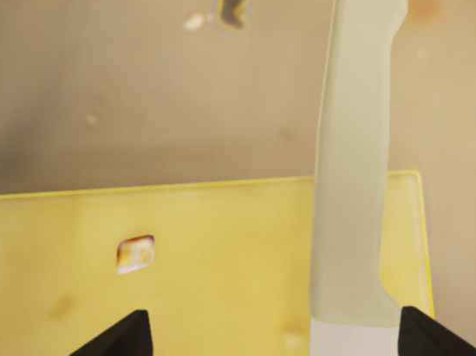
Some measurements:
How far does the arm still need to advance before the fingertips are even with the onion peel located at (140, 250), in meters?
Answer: 0.078 m
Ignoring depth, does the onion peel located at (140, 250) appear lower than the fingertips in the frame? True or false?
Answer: False
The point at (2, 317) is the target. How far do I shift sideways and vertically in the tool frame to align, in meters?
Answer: 0.118 m left, then 0.053 m down
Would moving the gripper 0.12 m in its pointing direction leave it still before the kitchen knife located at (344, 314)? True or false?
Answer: False
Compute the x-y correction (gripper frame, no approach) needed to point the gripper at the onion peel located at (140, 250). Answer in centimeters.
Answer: 5.8 cm left, then 2.7 cm down
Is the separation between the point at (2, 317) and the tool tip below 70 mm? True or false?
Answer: False
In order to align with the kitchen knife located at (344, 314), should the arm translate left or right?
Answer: Right
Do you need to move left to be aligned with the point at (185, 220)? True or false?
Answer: True
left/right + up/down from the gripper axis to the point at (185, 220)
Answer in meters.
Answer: 0.040 m left, then 0.017 m down
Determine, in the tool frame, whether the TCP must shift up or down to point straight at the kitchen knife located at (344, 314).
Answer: Down
